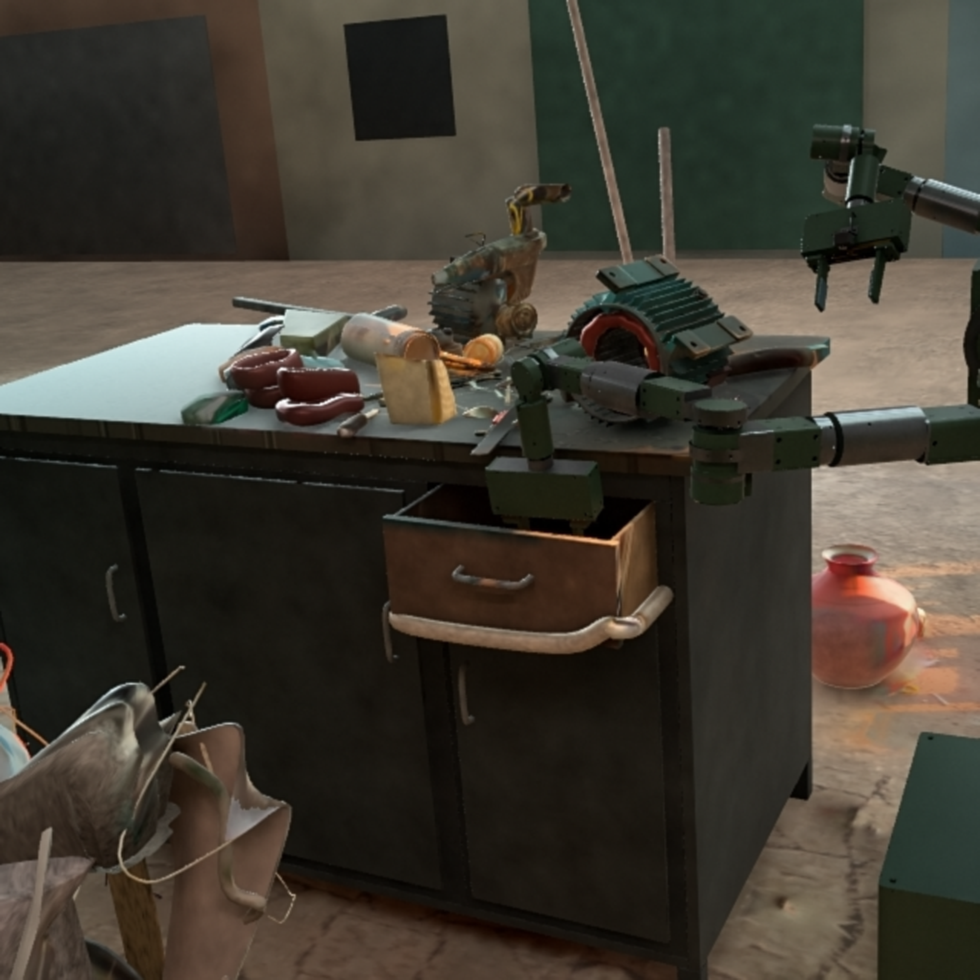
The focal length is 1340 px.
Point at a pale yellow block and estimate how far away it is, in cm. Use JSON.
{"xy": [417, 400], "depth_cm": 211.0}
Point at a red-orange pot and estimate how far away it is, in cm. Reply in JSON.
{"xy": [882, 613], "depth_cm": 316.9}
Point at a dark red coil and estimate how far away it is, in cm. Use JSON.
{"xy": [253, 374], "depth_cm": 226.8}
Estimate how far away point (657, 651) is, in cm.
198.3
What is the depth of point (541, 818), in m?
2.169
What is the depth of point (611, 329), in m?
1.997
